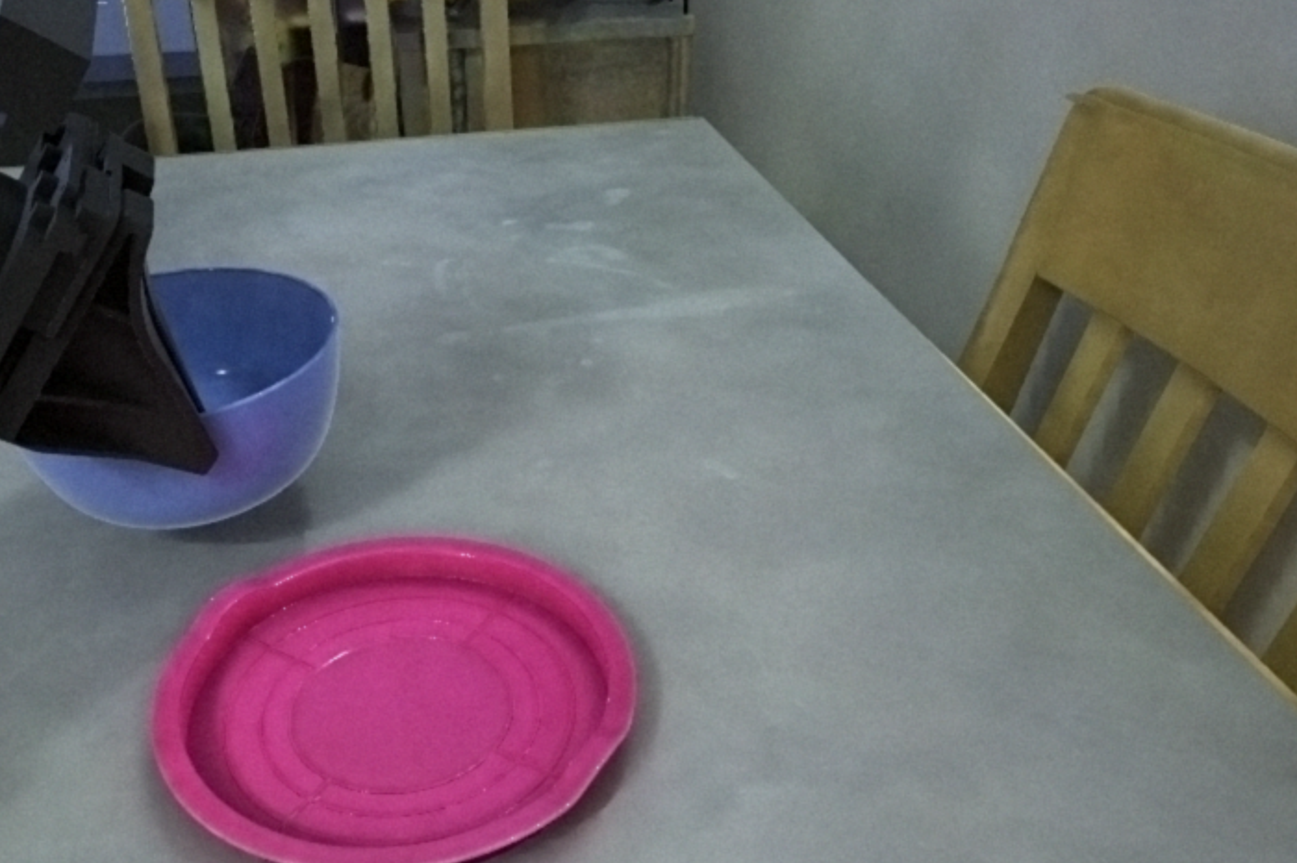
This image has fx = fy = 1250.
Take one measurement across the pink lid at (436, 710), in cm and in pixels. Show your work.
Actual size ≈ 17.3 cm
Edge pixels: (151, 710), (633, 710)
Size in the image = 633 − 151 = 482 px
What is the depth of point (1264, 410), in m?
0.56
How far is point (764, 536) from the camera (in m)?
0.56
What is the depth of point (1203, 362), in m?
0.59
